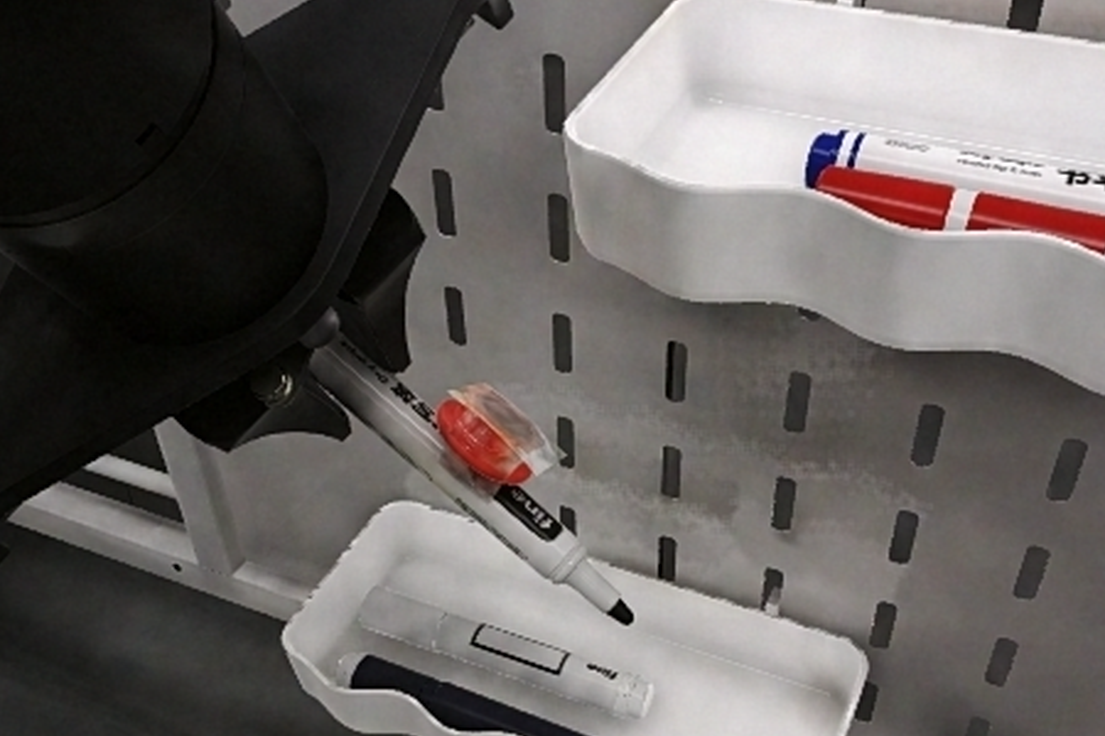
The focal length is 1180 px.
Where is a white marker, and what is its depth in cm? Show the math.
Pixel: (477, 457)
Edges: (457, 505), (530, 420)
Span in the image = sqrt((530 - 457)^2 + (505 - 420)^2) = 112 px
Physical span ≈ 3.0 cm
Distance from the camera = focal length * physical span / span in the image = 1180 * 3.0 / 112 = 31.6 cm
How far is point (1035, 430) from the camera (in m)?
0.335
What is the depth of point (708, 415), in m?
0.382
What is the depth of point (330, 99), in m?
0.240
